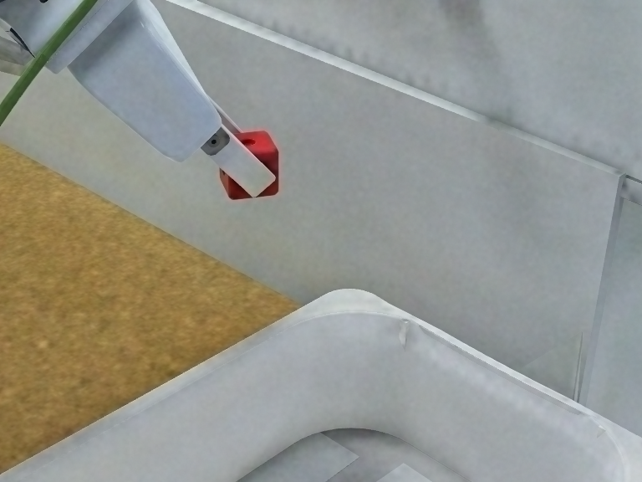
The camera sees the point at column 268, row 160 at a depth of 80.3 cm.
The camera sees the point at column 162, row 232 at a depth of 118.9 cm.
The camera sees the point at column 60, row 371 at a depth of 100.4 cm.
